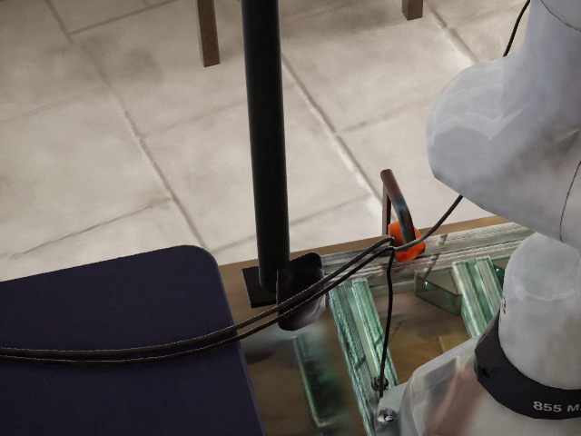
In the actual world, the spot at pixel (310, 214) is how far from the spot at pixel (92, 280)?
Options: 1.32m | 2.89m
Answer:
1.32m
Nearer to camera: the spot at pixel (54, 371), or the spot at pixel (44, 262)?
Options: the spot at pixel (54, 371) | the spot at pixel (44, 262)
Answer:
the spot at pixel (54, 371)
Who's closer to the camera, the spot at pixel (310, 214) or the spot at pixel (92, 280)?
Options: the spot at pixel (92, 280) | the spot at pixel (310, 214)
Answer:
the spot at pixel (92, 280)
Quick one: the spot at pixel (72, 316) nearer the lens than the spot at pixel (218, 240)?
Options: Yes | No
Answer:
Yes
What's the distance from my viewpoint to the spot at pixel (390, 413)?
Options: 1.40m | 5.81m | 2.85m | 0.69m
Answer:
1.40m
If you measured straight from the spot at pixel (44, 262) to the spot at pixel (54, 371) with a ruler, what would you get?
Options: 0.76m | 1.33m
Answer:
1.33m
